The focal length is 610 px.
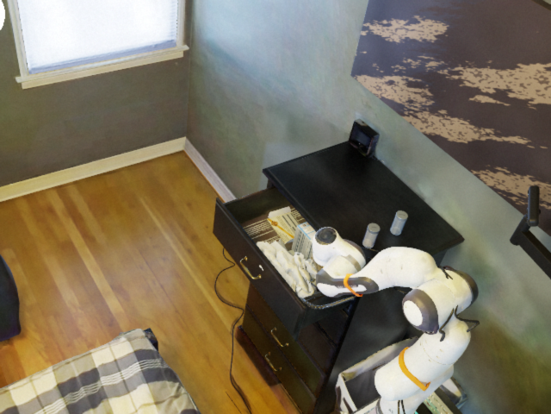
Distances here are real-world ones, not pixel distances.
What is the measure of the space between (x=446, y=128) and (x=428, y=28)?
0.36 m

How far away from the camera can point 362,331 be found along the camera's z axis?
245.6cm

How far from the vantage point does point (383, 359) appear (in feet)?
9.01

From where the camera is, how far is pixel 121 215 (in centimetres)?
380.4

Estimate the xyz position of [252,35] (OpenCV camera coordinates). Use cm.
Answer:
(-11.9, -88.9, 318.5)

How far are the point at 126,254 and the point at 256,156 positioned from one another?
0.95m

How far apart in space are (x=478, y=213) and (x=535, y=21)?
28.79 inches

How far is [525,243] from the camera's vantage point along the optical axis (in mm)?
1885

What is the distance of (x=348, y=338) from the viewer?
7.910 ft

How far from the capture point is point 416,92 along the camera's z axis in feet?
7.48

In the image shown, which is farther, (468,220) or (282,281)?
(468,220)

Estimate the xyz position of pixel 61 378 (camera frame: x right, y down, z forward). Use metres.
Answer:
(-0.810, 0.647, 2.318)

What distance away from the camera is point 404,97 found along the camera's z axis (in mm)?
2340

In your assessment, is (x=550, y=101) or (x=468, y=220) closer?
(x=550, y=101)

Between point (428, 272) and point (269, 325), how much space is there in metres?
1.40

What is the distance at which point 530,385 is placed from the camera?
2298 millimetres

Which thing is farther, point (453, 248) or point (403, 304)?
point (453, 248)
